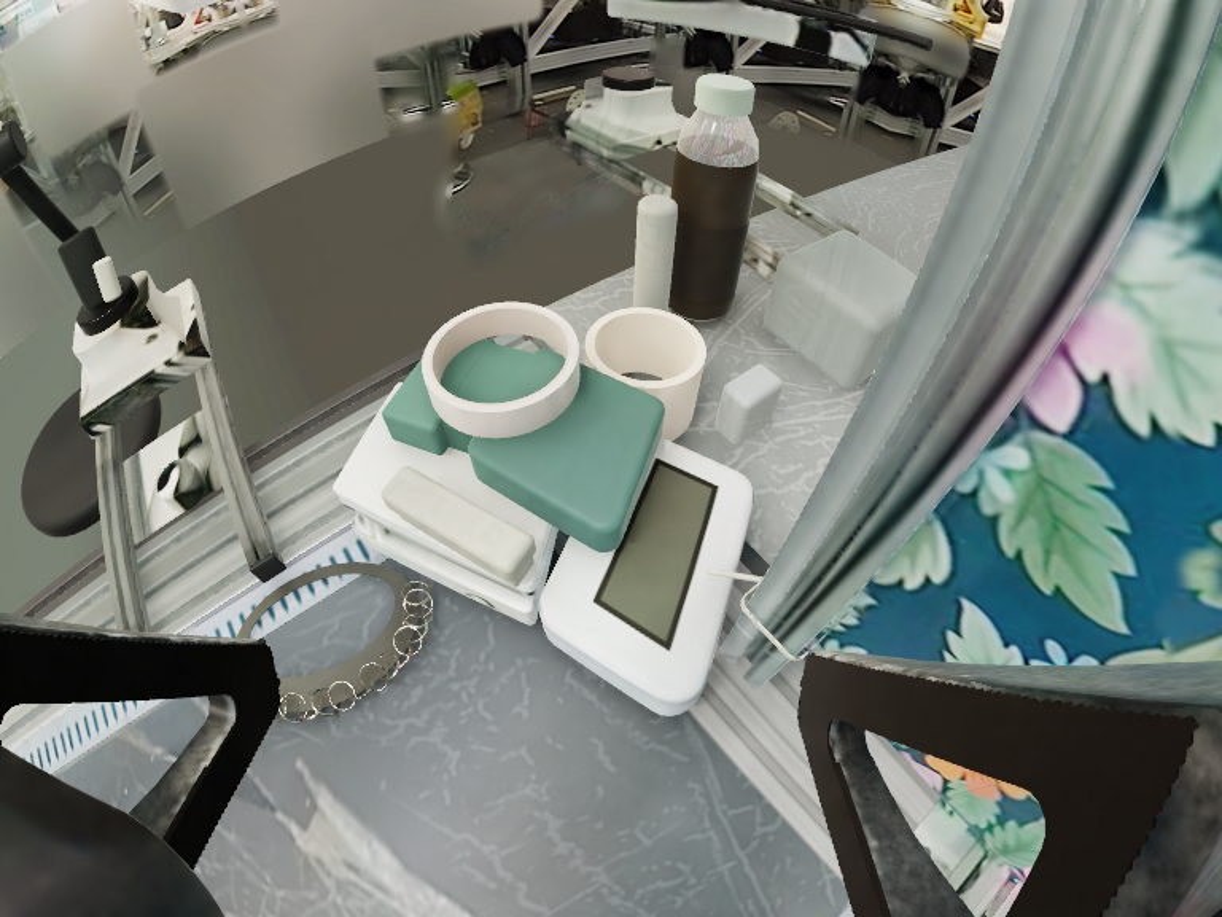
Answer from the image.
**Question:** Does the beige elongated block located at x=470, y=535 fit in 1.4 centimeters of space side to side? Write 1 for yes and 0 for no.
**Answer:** 0

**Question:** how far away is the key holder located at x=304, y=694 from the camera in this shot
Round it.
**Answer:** ~29 centimeters

